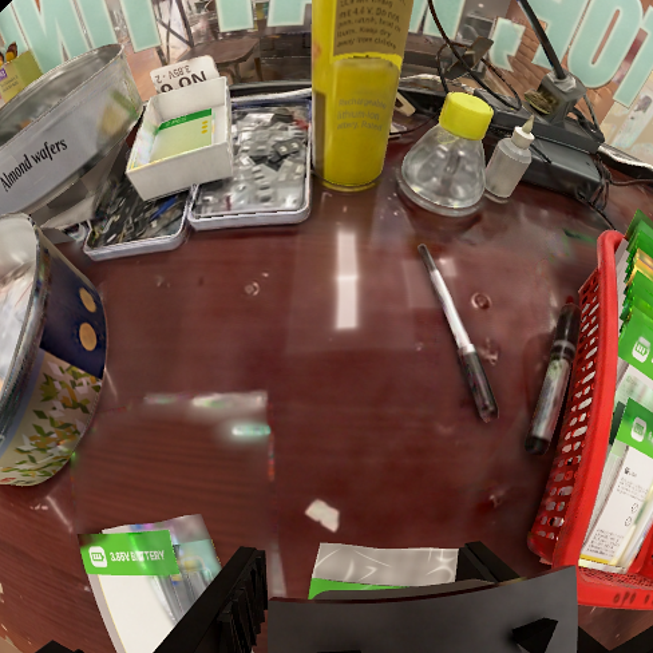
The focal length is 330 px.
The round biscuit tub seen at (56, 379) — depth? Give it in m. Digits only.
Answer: 0.158
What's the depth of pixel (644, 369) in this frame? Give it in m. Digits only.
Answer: 0.156
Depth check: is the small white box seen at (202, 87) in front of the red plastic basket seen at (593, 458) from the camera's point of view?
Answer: no
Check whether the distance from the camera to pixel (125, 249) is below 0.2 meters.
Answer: no
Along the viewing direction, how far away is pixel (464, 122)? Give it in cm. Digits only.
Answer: 20.8
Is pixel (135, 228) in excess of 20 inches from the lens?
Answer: no
